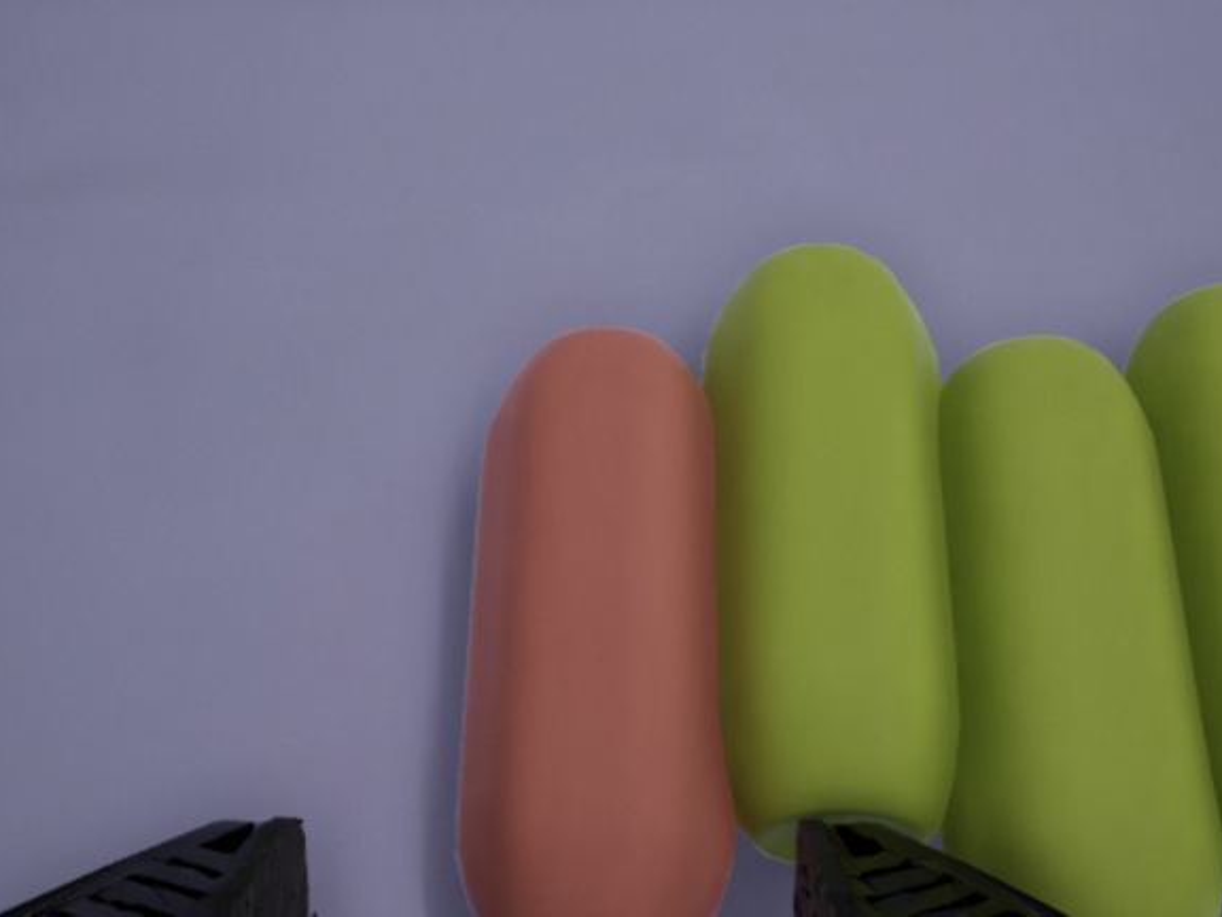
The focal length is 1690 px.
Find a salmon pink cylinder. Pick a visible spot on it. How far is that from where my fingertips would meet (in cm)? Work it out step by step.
Where the fingertips would meet: at (551, 854), depth ≈ 12.4 cm
Salmon pink cylinder: at (641, 809), depth ≈ 11.7 cm
Forward = object depth − fingertip depth = 11.7 − 12.4 = -0.7 cm
Right of the fingertips ≈ 0.7 cm
Down from the fingertips ≈ -0.5 cm
Distance = √(forward² + right² + down²) = √((-0.7)² + 0.7² + (-0.5)²) = 1.1 cm
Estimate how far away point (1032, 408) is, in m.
0.135
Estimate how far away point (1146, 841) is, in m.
0.116
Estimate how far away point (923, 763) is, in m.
0.122
